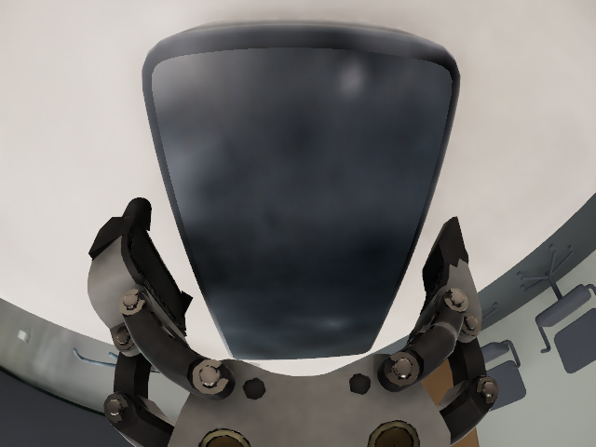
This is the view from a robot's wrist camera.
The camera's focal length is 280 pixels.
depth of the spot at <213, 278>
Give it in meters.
0.112
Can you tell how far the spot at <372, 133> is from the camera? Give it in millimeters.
68
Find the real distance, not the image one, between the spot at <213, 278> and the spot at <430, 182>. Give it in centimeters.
9.1
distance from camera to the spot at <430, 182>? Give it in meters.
0.080
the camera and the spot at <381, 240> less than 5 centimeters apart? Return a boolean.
false
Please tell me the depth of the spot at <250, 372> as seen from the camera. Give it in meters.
0.062
